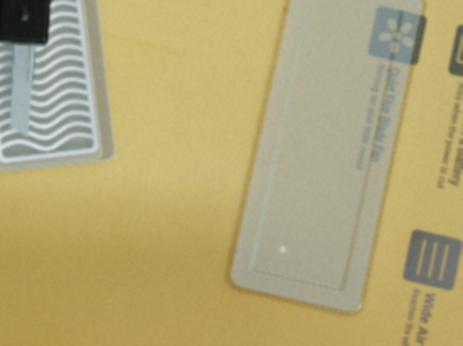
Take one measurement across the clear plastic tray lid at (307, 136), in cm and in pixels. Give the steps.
Real span ≈ 11.9 cm
Endpoints: (259, 126), (394, 156)
Apparent span = sqrt((394 - 259)^2 + (156 - 126)^2) = 138 px
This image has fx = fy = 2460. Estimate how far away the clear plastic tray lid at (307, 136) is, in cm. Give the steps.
Distance from the camera = focal length * real span / apparent span = 2460 * 11.9 / 138 = 212.1 cm
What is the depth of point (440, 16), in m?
2.139
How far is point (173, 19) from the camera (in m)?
2.131
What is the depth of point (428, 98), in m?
2.129
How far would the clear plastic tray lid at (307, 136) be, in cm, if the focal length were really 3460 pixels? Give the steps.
Distance from the camera = focal length * real span / apparent span = 3460 * 11.9 / 138 = 298.4 cm
